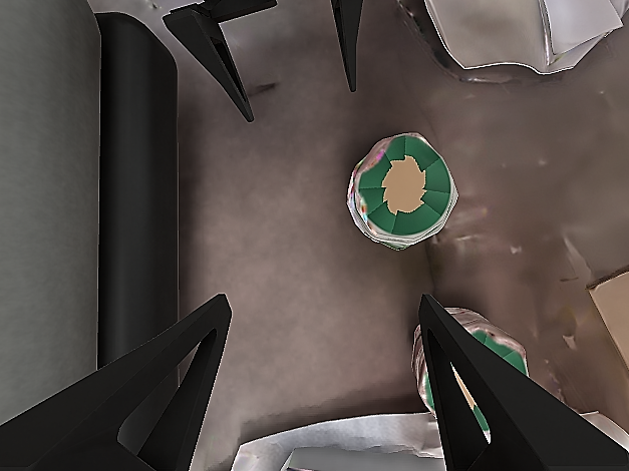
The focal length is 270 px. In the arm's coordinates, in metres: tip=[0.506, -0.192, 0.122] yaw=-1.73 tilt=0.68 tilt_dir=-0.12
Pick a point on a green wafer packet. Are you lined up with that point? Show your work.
Green wafer packet: pixel (408, 197)
Where the gripper would land if lowered straight down: (345, 273)
Offset right in the picture ≈ 0.059 m
Offset up in the picture ≈ 0.070 m
Picture right, in the arm's axes = (cos(yaw), sin(yaw)) = (cos(-1.73), sin(-1.73)) = (-0.159, -0.987)
Picture up, in the arm's axes = (-sin(yaw), cos(yaw)) = (0.987, -0.159)
Move = offset right * picture right + offset up * picture up = 0.059 * (-0.159, -0.987) + 0.070 * (0.987, -0.159) = (0.060, -0.069) m
Goal = tip + move = (0.506, -0.192) + (0.060, -0.069) = (0.566, -0.261) m
Distance to move = sqrt(0.060^2 + (-0.069)^2) = 0.091 m
Lined up (within 0.02 m)? 0.091 >= 0.02, so no
